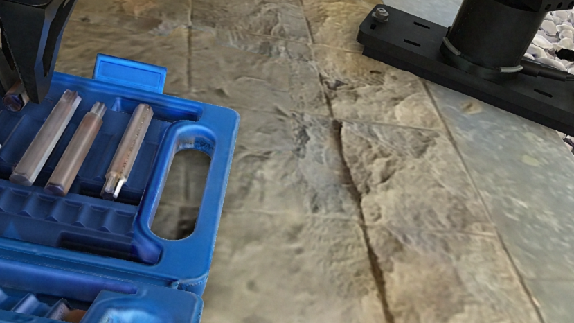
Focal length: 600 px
1. What's the distance to the spot at [262, 251] from the camera position (cm)? Number only.
31.4
2. What's the distance to the spot at [55, 117] from the camera position (cm)? Number only.
31.4
3. What's the distance to the spot at [476, 266] from the camera position (cm)? Number only.
34.1
4. What's the distance to the spot at [180, 224] from the camera position (cm)? Number only.
31.5
5. What's the distance to the spot at [367, 179] from the camera position (cm)? Number only.
37.8
6. What's the distance to the spot at [228, 91] from the camera position (cm)? Number only.
42.1
